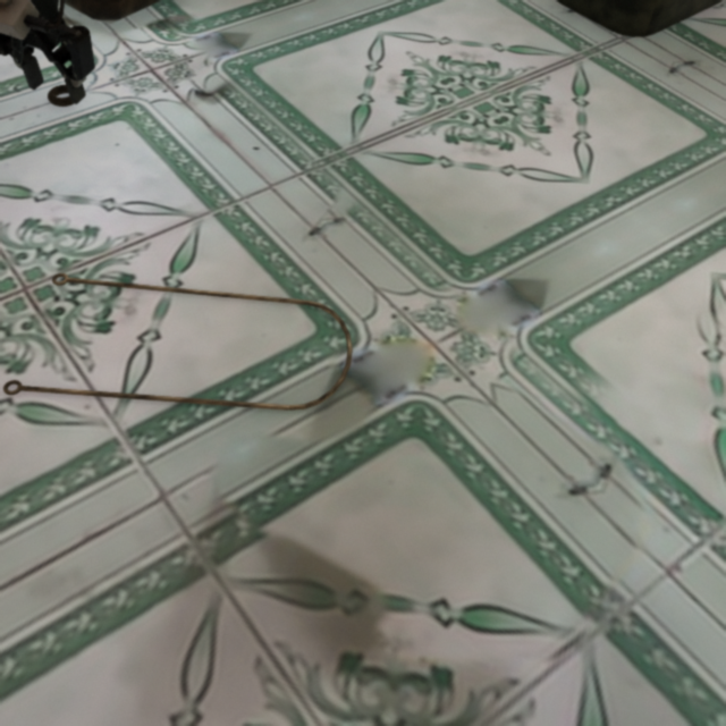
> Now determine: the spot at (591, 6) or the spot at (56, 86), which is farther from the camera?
The spot at (591, 6)
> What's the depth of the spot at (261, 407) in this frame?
0.792 m
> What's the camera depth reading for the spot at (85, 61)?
1.015 m
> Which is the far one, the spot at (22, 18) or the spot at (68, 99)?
The spot at (68, 99)
